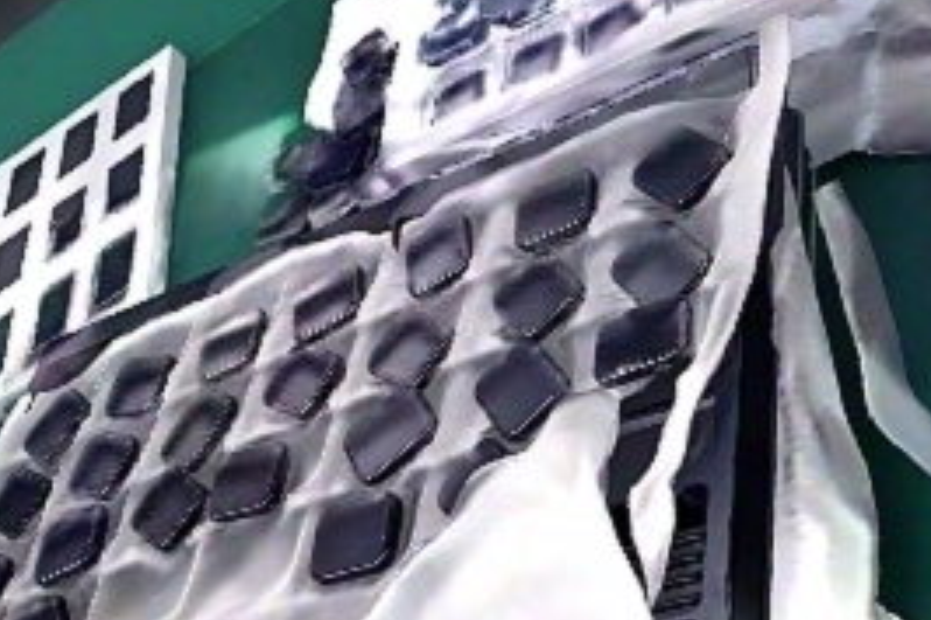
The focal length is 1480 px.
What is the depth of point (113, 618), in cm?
73.4
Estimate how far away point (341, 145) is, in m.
0.957
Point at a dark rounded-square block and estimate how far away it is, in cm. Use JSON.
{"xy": [698, 169], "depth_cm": 68.2}
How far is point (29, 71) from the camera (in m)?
1.398
